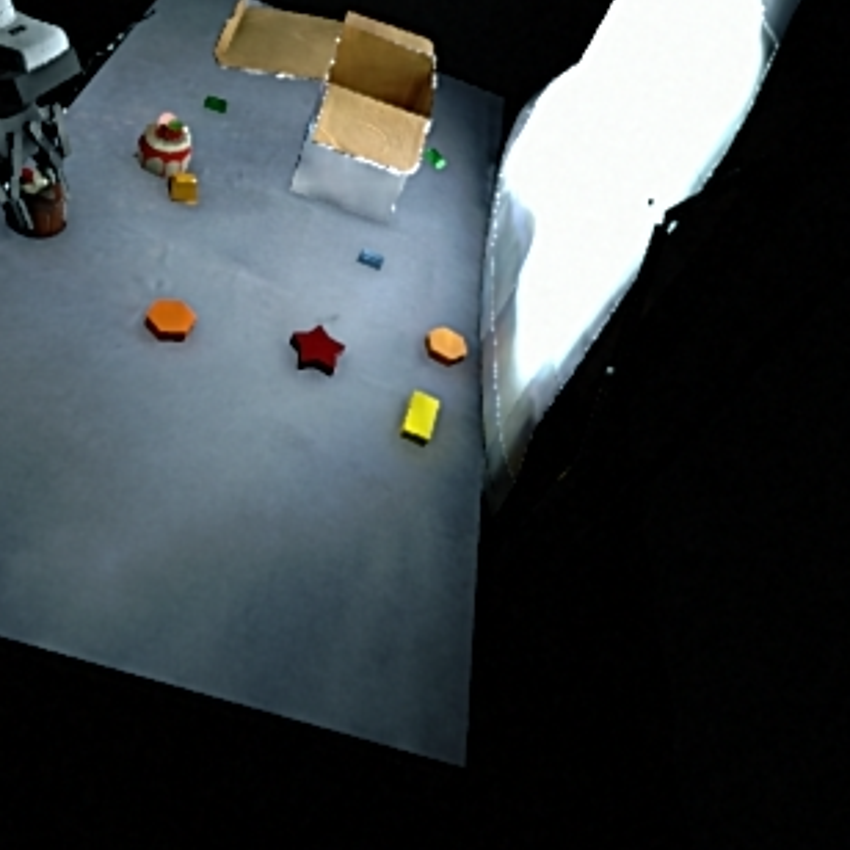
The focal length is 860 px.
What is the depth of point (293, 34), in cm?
112.6
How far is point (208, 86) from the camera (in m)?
1.269
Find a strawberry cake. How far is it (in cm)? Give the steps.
Location: (166, 136)
Opposite edges: (151, 173), (181, 123)
Size in pixels = sqrt((181 - 151)^2 + (173 - 123)^2) = 58 px
Physical size ≈ 7.5 cm
Distance = focal length * physical size / size in pixels = 860 * 7.5 / 58 = 111.2 cm
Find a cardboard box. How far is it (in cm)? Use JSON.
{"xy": [387, 125], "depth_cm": 103.9}
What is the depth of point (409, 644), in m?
0.749
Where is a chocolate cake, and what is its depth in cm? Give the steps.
Location: (45, 216)
Opposite edges: (35, 166), (35, 239)
Size in pixels = 239 - 166 = 73 px
Physical size ≈ 7.8 cm
Distance = focal length * physical size / size in pixels = 860 * 7.8 / 73 = 91.9 cm
